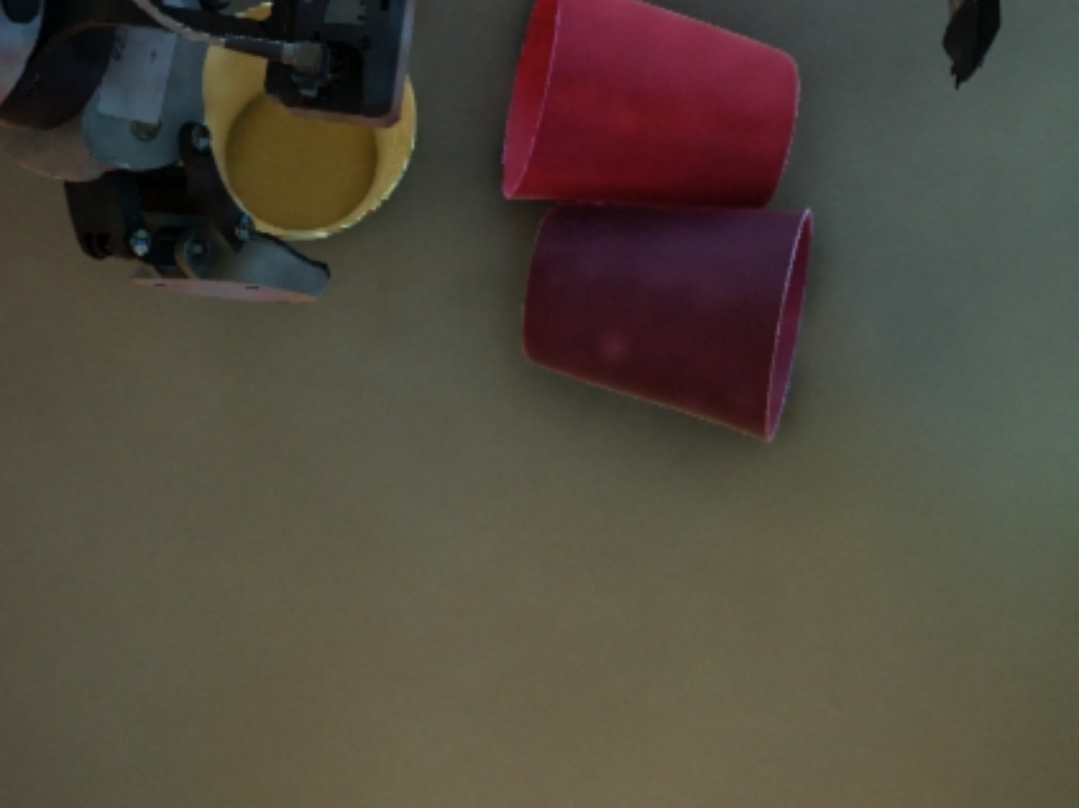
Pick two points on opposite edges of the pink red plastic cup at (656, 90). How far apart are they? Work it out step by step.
Actual size: about 6.4 cm
Endpoints: (634, 204), (672, 12)
Size in pixels = sqrt((672 - 634)^2 + (204 - 12)^2) = 196 px
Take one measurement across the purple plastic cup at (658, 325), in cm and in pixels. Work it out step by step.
Actual size: about 6.4 cm
Endpoints: (645, 400), (680, 207)
Size in pixels = sqrt((680 - 645)^2 + (400 - 207)^2) = 196 px
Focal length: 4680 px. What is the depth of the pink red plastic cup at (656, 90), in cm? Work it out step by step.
Distance from the camera = focal length * actual size / size in pixels = 4680 * 6.4 / 196 = 152.8 cm
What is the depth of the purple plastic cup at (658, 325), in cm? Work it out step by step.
Distance from the camera = focal length * actual size / size in pixels = 4680 * 6.4 / 196 = 152.8 cm
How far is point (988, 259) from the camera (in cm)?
157.9
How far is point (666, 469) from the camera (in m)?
1.571
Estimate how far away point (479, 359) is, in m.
1.575
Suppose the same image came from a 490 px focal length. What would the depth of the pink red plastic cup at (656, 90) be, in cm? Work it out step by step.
Distance from the camera = focal length * actual size / size in pixels = 490 * 6.4 / 196 = 16.0 cm
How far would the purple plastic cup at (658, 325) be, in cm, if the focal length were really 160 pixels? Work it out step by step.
Distance from the camera = focal length * actual size / size in pixels = 160 * 6.4 / 196 = 5.2 cm
